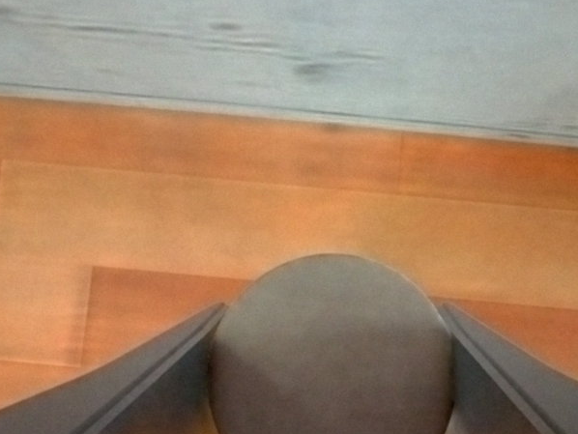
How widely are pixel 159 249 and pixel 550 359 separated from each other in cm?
12.2

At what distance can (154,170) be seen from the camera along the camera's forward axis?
223mm

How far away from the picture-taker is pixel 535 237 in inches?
8.32

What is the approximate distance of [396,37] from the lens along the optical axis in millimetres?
139

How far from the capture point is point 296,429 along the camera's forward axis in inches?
3.28

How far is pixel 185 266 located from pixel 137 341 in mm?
26

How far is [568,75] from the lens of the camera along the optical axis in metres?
0.149

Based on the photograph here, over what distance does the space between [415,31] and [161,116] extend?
0.109m

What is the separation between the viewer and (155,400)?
6.5 cm

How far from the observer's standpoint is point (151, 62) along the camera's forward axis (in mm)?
176

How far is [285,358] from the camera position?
0.084m

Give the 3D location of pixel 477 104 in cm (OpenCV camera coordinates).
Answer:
(4.8, -2.9, 18.0)

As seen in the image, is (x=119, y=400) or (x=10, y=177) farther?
(x=10, y=177)

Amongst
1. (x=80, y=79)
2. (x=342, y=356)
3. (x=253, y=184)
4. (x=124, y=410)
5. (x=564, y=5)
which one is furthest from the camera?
(x=253, y=184)

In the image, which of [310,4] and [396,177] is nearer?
[310,4]

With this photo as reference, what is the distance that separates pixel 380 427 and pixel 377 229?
13.5 cm

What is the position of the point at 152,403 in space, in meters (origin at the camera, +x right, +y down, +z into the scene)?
(-0.012, 0.017, 0.064)
